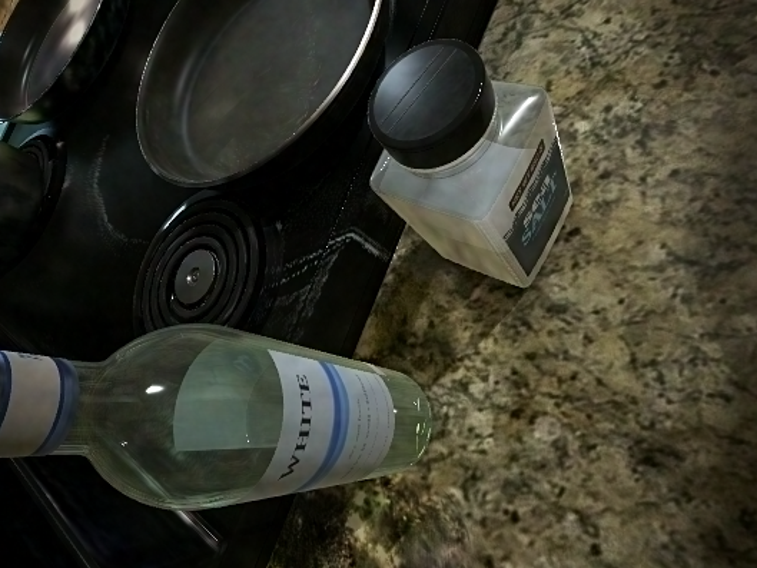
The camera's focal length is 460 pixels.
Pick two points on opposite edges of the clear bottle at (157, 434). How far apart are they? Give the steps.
True span ≈ 6.4 cm
Edge pixels: (157, 329), (157, 507)
Span in pixels = 507 - 329 = 178 px
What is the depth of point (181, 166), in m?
0.440
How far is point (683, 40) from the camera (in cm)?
30.8
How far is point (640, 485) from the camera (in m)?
0.258
